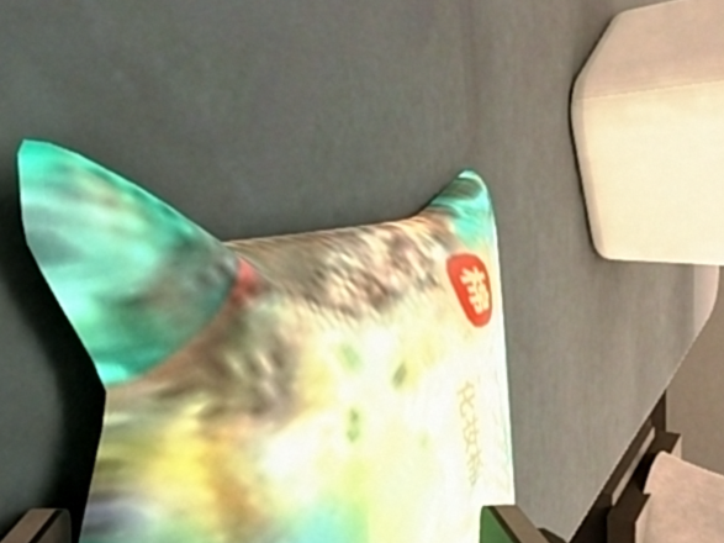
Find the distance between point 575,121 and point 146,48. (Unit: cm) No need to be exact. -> about 30 centimeters
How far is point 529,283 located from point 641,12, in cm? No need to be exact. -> about 20 centimeters
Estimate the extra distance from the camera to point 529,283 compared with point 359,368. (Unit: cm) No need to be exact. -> about 19 centimeters
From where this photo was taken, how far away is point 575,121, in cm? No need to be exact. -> about 39 centimeters
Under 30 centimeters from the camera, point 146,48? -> yes
